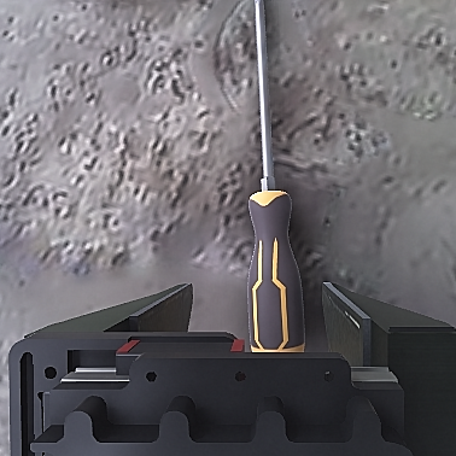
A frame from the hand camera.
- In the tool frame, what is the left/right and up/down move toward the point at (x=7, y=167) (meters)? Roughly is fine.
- The gripper should go 0.18 m to the left and 0.09 m up.
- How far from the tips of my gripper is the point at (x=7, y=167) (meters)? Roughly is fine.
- approx 0.20 m
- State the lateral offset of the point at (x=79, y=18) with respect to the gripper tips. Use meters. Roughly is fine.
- I'd say 0.13 m to the left.
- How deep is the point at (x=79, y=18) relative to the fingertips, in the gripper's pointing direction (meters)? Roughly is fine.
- The point at (x=79, y=18): 0.05 m.
